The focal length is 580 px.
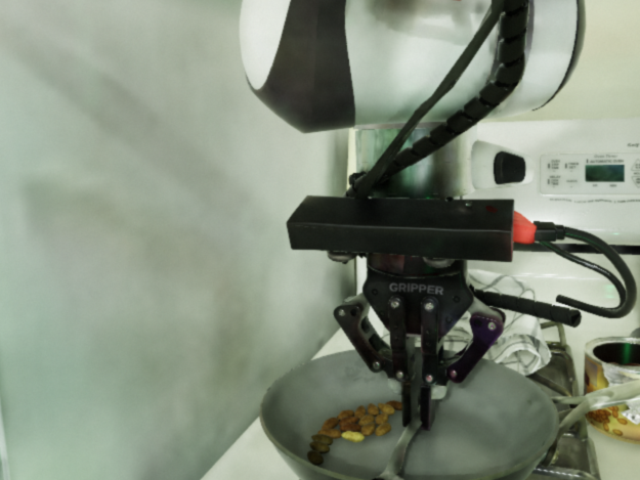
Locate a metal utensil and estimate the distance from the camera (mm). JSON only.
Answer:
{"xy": [398, 450], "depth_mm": 400}

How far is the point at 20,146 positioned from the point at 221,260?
0.781 feet

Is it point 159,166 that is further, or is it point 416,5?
point 159,166

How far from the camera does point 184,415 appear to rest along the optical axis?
0.490m

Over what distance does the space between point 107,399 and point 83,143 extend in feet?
0.564

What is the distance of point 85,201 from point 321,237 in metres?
0.154

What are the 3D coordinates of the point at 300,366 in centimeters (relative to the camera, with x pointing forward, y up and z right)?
(48.1, -10.4, -1.5)

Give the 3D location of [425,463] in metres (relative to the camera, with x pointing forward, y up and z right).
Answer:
(0.408, -0.156, 0.074)

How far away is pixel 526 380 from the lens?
44.0 cm

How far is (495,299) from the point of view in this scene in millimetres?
431

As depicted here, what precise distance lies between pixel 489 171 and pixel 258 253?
0.943 feet

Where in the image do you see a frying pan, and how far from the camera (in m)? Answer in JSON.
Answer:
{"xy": [502, 415], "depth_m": 0.446}

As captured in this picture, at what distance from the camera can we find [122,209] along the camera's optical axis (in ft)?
1.334

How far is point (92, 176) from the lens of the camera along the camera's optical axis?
378 mm

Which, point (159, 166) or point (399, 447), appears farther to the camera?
point (159, 166)

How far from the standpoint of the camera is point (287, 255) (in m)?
0.684

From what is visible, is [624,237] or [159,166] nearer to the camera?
[159,166]

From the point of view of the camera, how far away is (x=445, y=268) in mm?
395

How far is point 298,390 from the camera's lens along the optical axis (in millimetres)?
469
